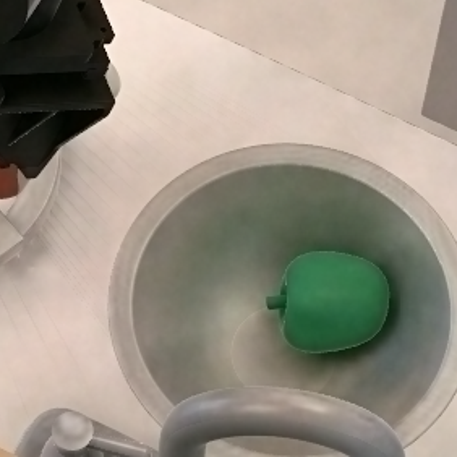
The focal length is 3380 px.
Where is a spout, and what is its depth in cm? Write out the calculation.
Position in the image: (357, 430)
Opposite edges: (163, 421), (385, 421)
Span in the image = 385 - 163 = 222 px
Real span: about 8.7 cm
Distance from the camera = focal length * real span / span in the image = 3380 * 8.7 / 222 = 132.5 cm
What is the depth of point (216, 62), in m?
1.555
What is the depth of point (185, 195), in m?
1.522
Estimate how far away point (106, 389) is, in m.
1.479
